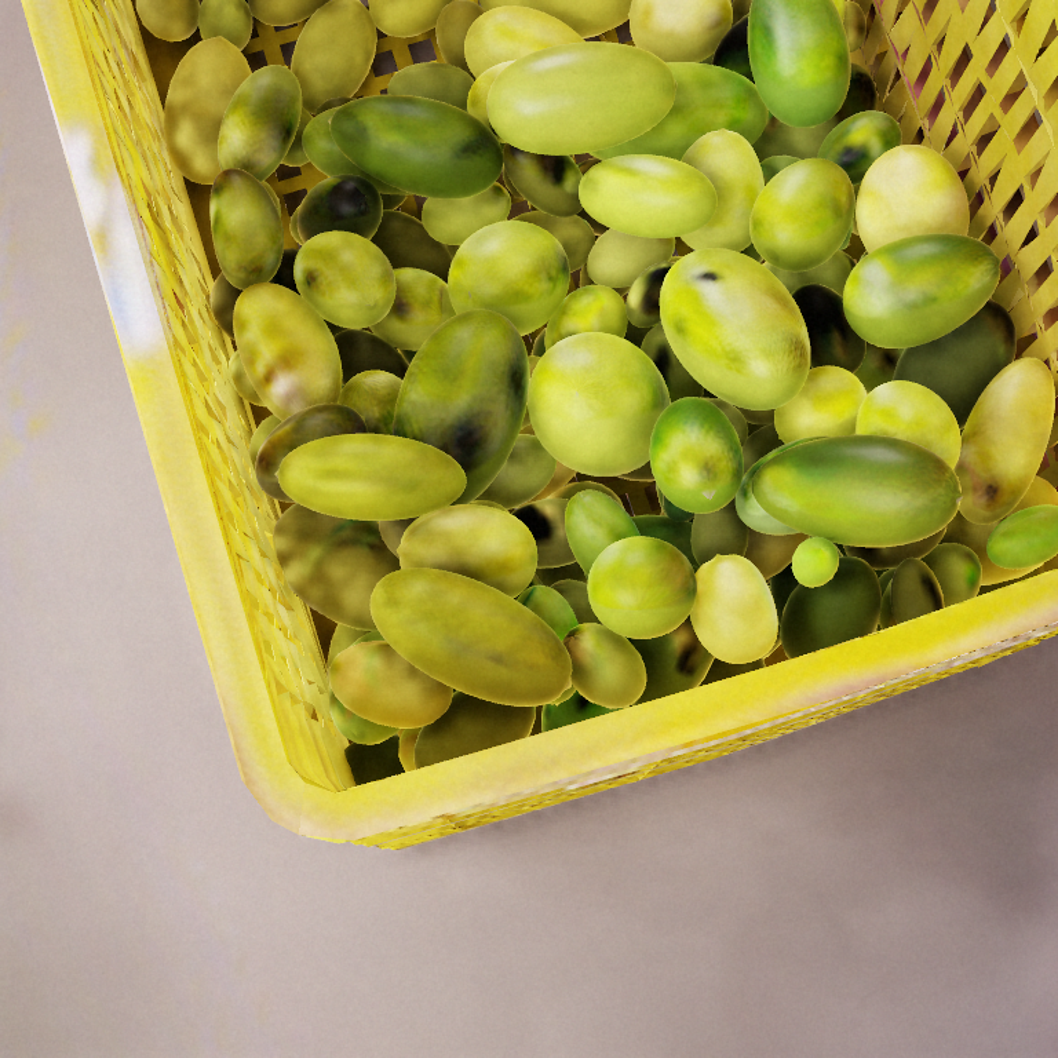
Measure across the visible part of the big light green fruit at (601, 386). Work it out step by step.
Actual span ≈ 5.6 cm
Opposite edges: (571, 468), (620, 337)
Span in the image = √((620 − 571)² + (468 − 337)²) = 140 px
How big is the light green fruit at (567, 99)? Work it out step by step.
Actual span ≈ 7.9 cm
Opposite edges: (487, 113), (676, 81)
Span in the image = √((676 − 487)² + (113 − 81)²) = 192 px
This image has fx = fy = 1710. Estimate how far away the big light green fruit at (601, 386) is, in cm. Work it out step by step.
Distance from the camera = focal length × actual span / span in the image = 1710 × 5.6 / 140 = 68.4 cm
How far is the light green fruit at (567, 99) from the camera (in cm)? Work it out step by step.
Distance from the camera = focal length × actual span / span in the image = 1710 × 7.9 / 192 = 70.4 cm
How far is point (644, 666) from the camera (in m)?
0.648
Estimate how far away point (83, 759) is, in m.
0.772
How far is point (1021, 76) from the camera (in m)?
0.651
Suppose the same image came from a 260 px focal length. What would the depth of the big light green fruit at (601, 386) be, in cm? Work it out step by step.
Distance from the camera = focal length × actual span / span in the image = 260 × 5.6 / 140 = 10.4 cm
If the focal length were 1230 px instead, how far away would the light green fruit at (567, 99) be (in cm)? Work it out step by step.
Distance from the camera = focal length × actual span / span in the image = 1230 × 7.9 / 192 = 50.6 cm
